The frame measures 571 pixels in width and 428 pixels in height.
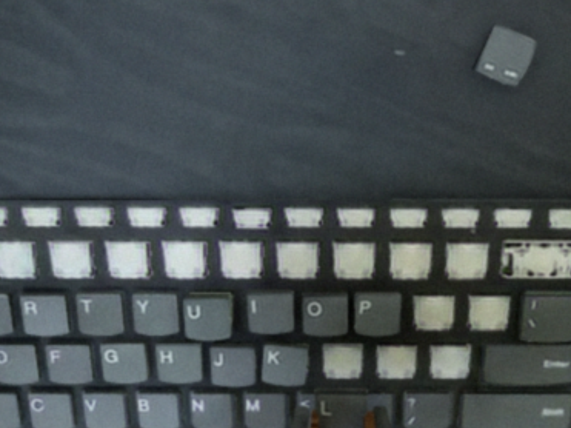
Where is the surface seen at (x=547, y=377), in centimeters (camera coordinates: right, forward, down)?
(9.2, 17.8, 5.7)

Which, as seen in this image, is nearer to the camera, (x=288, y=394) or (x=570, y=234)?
(x=570, y=234)

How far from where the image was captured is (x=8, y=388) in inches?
7.86

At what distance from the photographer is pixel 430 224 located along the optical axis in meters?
0.167

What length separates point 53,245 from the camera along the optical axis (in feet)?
0.594

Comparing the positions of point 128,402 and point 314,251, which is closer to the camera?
point 314,251

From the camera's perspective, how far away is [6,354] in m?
0.193

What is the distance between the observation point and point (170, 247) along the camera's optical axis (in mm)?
177

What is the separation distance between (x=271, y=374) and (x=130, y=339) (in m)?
0.051

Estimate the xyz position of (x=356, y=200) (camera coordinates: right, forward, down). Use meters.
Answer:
(0.024, 0.168, -0.004)

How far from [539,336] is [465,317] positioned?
1.02 inches

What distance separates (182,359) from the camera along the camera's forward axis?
187 mm

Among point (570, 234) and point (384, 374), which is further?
point (384, 374)

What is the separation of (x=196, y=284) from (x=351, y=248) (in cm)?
5.4

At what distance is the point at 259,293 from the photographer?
0.177 metres

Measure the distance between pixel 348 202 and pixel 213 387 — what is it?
0.083 m

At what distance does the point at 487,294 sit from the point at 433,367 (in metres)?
0.032

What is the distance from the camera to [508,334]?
0.579ft

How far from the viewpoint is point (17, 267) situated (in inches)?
7.26

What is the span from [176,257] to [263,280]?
3.0 cm

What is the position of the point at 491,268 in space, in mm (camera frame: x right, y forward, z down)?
(70, 170, 18)
